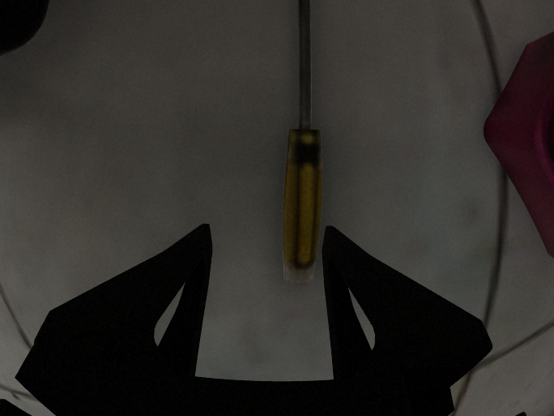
Along the depth axis, the point at (526, 203) lies beyond the point at (511, 108) by 0.035 m.
Along the depth axis, the yellow screwdriver near (303, 179) lies beyond the point at (367, 276) by 0.069 m.
The point at (284, 256) lies at roughly 0.153 m from the camera.
Seen from the camera, the point at (309, 130) lies at a depth of 0.133 m.
The range from the camera to the point at (304, 170) is 0.136 m.
